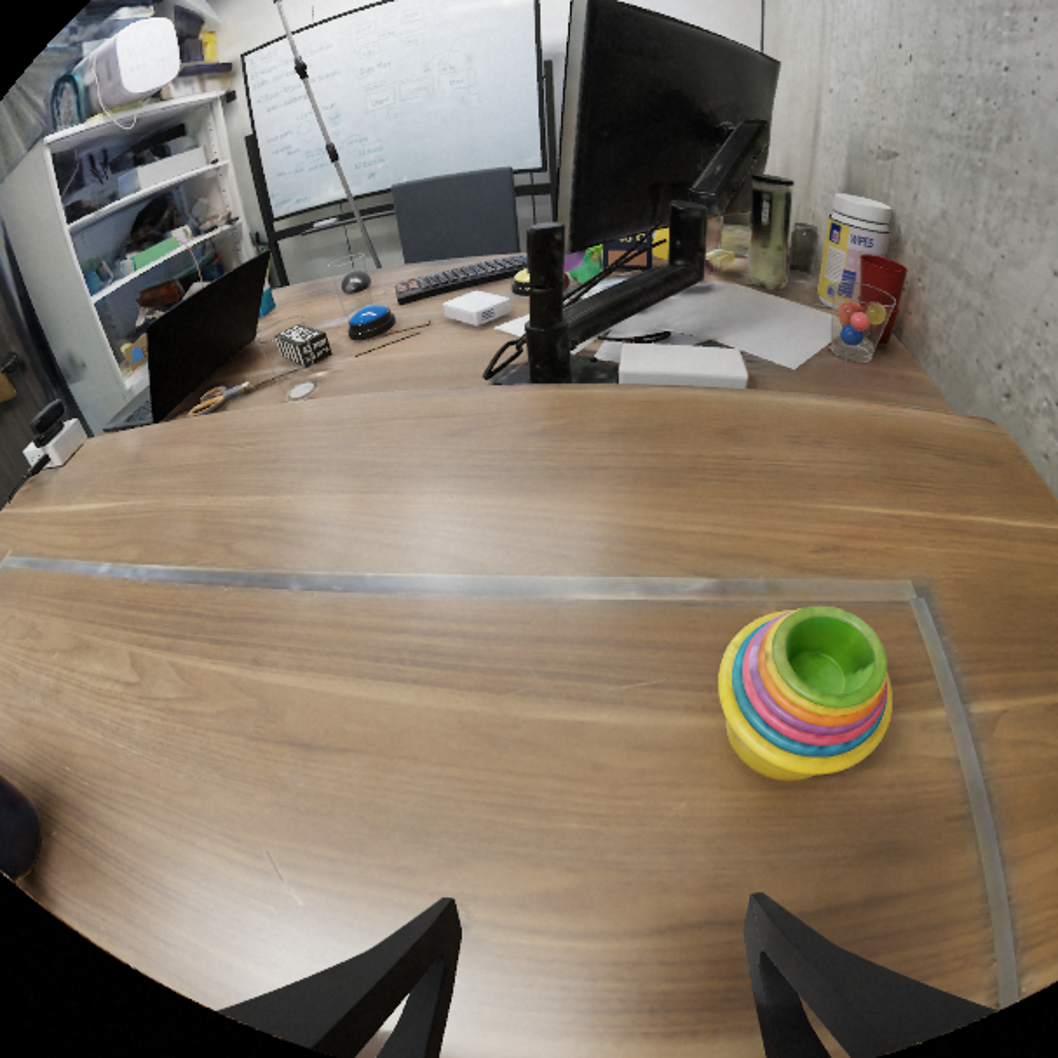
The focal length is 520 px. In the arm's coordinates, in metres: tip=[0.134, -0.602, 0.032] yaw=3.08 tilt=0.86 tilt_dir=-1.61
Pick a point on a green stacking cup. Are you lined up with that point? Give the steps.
Green stacking cup: pixel (834, 663)
Where the gripper would land, going straight down: (609, 930)
Gap right in the picture ≈ 0.106 m
Gap up in the picture ≈ 0.109 m
Picture right, in the arm's axes = (cos(yaw), sin(yaw)) = (cos(3.08), sin(3.08)) = (-0.998, 0.062)
Picture up, in the arm's axes = (-sin(yaw), cos(yaw)) = (-0.062, -0.998)
Move = gap right × picture right + gap up × picture up = 0.106 × (-0.998, 0.062) + 0.109 × (-0.062, -0.998) = (-0.113, -0.102) m
Target = tip + move = (0.134, -0.602) + (-0.113, -0.102) = (0.021, -0.704) m
Distance to move = √((-0.113)² + (-0.102)²) = 0.152 m
Lined up (within 0.02 m)? 0.152 ≥ 0.02, so no
